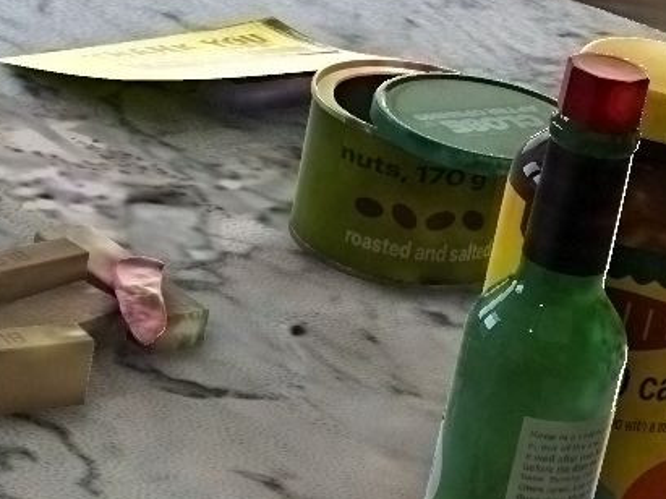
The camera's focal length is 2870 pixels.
Check whether the spot at pixel (399, 115) lies at a greater depth than the green bottle at (563, 400). (yes/no)
Answer: Yes.
In this image, which is closer: the spot at pixel (661, 477) or the spot at pixel (426, 258)?
Answer: The closer one is the spot at pixel (661, 477).
For the log: distance between the spot at pixel (438, 125) and the green bottle at (563, 400)?
Answer: About 0.254 m, straight-line.
Tell me how much more distant the spot at pixel (112, 38) is than the spot at pixel (438, 125).
Answer: I'd say 0.223 m.
Please determine how far apart the spot at pixel (661, 477) and the spot at pixel (399, 115) are.
Answer: About 0.224 m.
Camera-to-spot at pixel (33, 60) range?
Answer: Somewhere near 1.237 m.
How distant is the spot at pixel (57, 114) from the spot at pixel (112, 38)?
Answer: It comes to 0.106 m.
Need depth of the spot at pixel (57, 114) from the camera.
Answer: Somewhere near 1.196 m.
